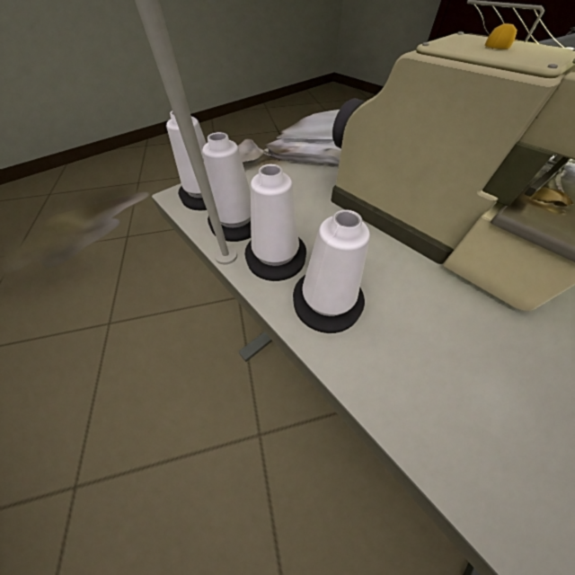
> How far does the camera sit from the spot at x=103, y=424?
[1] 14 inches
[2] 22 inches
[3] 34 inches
[3] 34 inches
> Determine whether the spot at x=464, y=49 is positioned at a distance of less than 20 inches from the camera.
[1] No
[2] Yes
[2] Yes
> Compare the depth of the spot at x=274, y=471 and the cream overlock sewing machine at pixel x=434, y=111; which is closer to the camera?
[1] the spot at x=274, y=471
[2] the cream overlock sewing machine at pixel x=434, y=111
[2] the cream overlock sewing machine at pixel x=434, y=111
